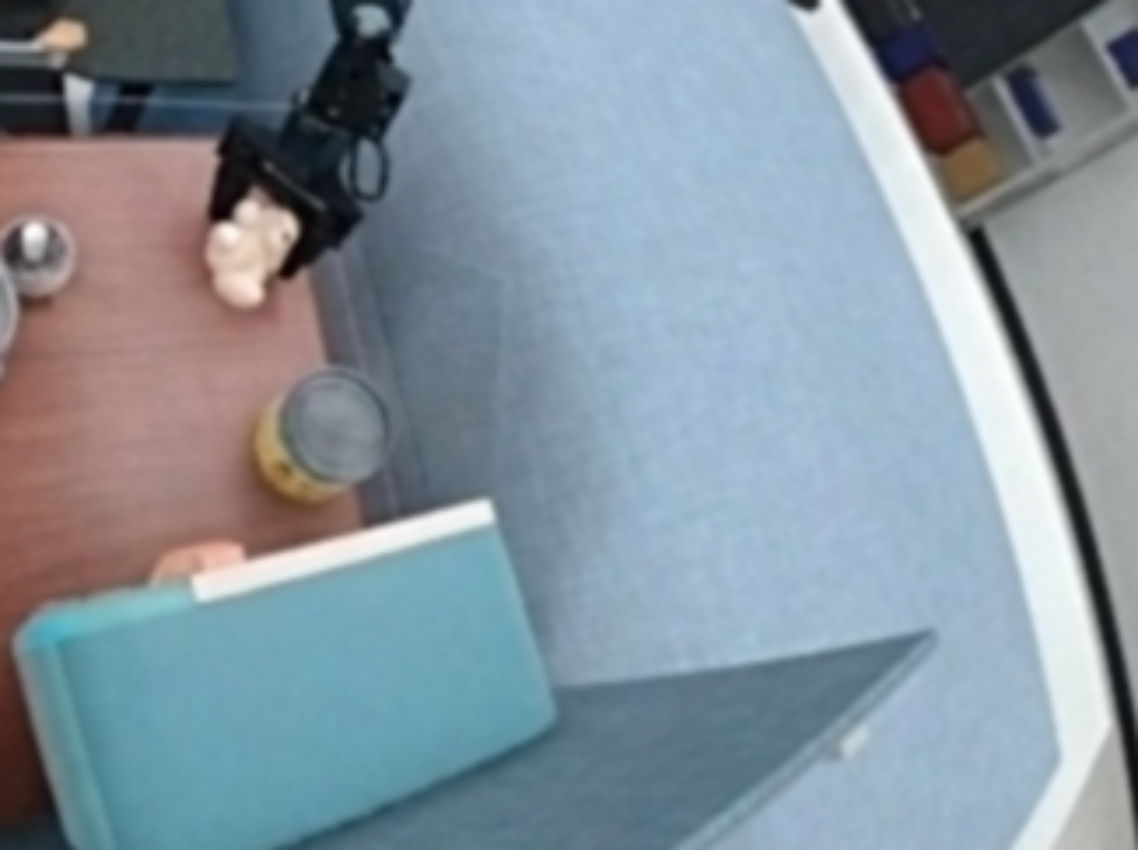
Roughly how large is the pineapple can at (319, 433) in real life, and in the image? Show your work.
Physical span ≈ 8.4 cm
Edges: (255, 468), (384, 399)
Span in pixels = √((384 − 255)² + (468 − 399)²) = 146 px
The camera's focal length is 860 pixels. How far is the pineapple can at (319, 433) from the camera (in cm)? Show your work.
Depth = focal length × physical span ÷ span in pixels = 860 × 8.4 ÷ 146 = 49.5 cm
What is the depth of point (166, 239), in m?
0.505
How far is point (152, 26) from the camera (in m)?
0.607
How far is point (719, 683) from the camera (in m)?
0.333
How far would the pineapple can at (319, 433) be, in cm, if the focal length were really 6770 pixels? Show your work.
Depth = focal length × physical span ÷ span in pixels = 6770 × 8.4 ÷ 146 = 389.5 cm
